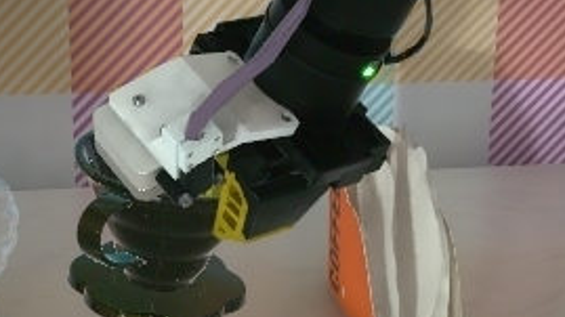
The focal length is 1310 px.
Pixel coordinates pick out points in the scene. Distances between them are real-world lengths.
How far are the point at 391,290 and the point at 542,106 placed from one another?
0.387 meters

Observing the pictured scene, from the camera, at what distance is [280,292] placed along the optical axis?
2.874 ft

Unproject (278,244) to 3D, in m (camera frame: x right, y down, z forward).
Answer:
(-0.003, 0.063, 0.954)

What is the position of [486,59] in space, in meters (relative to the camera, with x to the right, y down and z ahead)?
(0.171, -0.083, 1.095)

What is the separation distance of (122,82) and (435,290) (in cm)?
36.3

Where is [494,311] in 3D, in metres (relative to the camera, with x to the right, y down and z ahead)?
(0.141, 0.101, 0.856)

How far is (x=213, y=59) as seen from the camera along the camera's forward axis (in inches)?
23.87

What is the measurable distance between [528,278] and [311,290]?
0.155m

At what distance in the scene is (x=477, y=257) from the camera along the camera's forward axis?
94.1cm

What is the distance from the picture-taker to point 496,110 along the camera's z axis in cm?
111.1

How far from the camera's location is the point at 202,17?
103.5 centimetres

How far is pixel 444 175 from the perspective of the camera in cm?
110.3

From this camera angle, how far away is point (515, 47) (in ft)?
3.598

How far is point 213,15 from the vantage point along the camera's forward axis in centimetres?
103.6

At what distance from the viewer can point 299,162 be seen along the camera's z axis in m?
0.592
